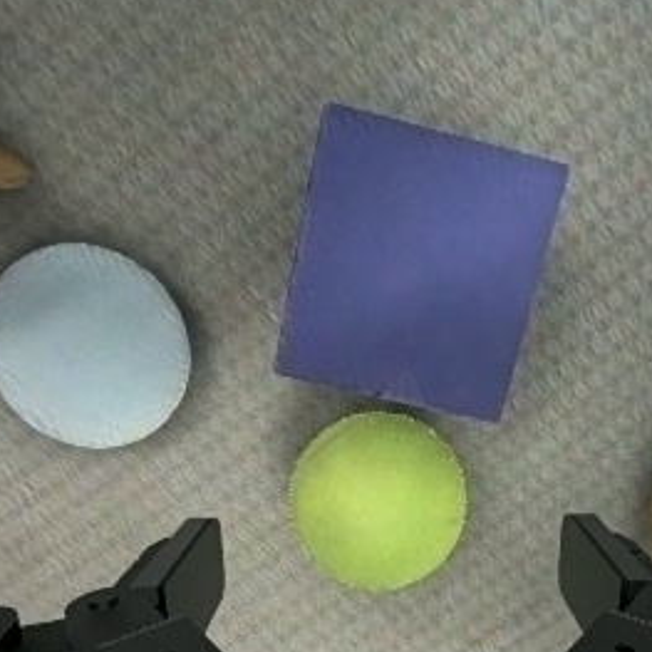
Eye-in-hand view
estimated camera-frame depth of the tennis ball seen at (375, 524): 18.1 cm
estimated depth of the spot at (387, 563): 18.3 cm
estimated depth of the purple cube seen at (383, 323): 17.1 cm
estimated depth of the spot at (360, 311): 17.1 cm
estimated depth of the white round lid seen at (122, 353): 23.8 cm
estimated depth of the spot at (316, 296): 17.2 cm
